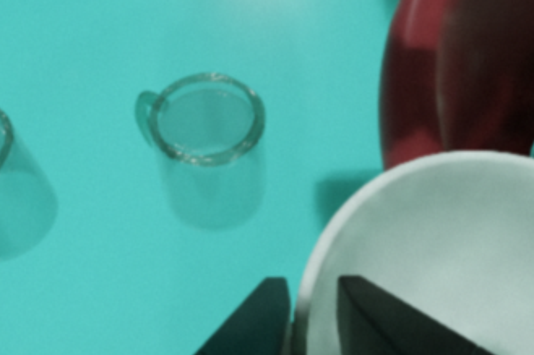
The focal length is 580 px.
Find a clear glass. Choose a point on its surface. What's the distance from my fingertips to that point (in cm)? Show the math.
Where the fingertips would meet: at (306, 304), depth ≈ 10.7 cm
Clear glass: at (226, 153), depth ≈ 28.5 cm
Ahead = object depth − fingertip depth = 28.5 − 10.7 = 17.8 cm
Right of the fingertips ≈ -2.4 cm
Down from the fingertips ≈ -3.0 cm
Straight-line distance = √(ahead² + right² + down²) = √(17.8² + (-2.4)² + (-3.0)²) = 18.2 cm
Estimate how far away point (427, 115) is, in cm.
19.5
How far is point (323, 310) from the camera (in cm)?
12.1
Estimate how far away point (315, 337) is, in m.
0.12
